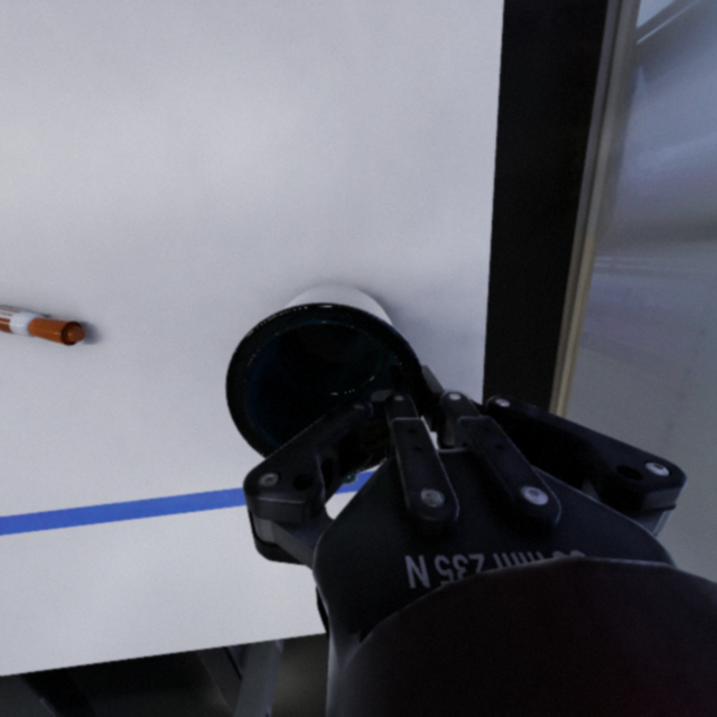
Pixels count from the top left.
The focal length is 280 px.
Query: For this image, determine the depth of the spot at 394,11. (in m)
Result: 0.166
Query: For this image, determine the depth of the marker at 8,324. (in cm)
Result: 19.8
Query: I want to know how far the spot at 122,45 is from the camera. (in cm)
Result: 16.4
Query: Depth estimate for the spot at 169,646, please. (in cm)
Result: 36.9
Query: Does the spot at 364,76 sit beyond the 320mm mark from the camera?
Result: no
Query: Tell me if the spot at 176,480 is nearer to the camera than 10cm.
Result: no
